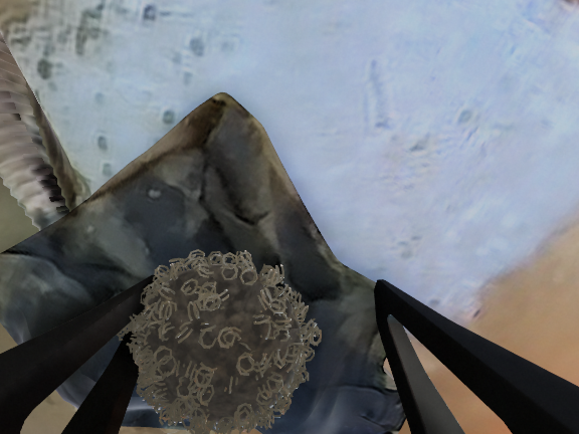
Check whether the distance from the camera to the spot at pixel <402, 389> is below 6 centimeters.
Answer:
no
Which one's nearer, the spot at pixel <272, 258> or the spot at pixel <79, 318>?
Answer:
spot at pixel <79, 318>
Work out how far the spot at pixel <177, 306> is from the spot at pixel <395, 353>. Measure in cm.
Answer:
8
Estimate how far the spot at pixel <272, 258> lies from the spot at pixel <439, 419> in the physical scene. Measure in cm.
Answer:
8
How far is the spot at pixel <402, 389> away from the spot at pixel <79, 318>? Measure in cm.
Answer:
11
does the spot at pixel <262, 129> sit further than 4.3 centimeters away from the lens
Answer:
yes
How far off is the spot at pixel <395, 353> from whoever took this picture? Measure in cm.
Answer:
10
